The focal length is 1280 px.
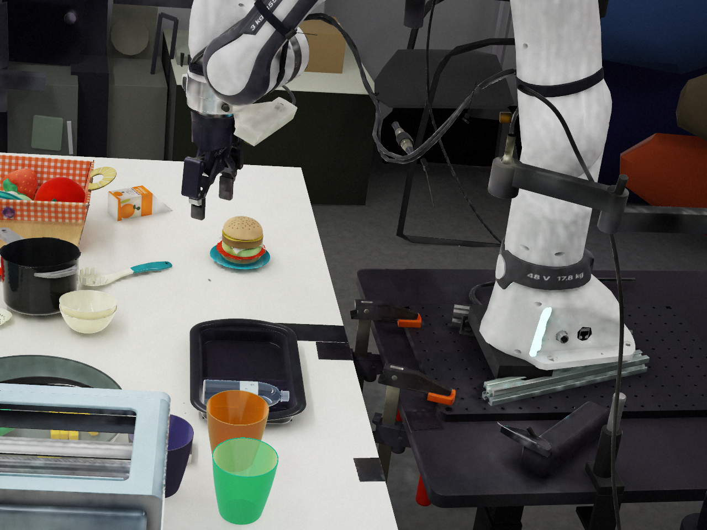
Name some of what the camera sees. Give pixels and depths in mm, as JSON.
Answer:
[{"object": "cream bowl", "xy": [85, 308], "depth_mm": 1891}, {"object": "pasta server", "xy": [101, 280], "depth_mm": 1978}, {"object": "toy juice carton", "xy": [121, 201], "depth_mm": 2186}, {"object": "toy hamburger", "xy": [246, 235], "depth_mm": 2079}, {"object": "green cup", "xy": [245, 499], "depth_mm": 1491}, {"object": "black pot", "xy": [43, 268], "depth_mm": 1837}]

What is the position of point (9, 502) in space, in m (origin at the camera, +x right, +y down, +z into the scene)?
(-0.329, 0.227, 1.222)

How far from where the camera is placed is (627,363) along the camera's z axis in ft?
6.045

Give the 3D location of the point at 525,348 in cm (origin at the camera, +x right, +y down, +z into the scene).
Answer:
(23.9, 11.6, 178.1)

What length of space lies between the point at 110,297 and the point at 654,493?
82.1 centimetres

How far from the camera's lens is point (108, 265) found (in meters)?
2.055

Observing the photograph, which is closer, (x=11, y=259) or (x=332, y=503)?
(x=332, y=503)

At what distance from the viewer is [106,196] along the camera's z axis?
7.493 ft

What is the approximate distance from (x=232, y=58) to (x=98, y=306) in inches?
17.27

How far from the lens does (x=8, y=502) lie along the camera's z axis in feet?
4.012

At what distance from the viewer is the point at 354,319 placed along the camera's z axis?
357.7 cm

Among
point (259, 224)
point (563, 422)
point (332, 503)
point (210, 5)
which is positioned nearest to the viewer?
point (332, 503)

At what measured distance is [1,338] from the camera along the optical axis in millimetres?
1825

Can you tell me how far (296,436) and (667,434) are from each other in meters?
0.508

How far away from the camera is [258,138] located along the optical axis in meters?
1.840

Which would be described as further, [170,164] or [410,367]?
[170,164]

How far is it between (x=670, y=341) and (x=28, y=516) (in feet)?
3.588

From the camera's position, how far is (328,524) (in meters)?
1.542
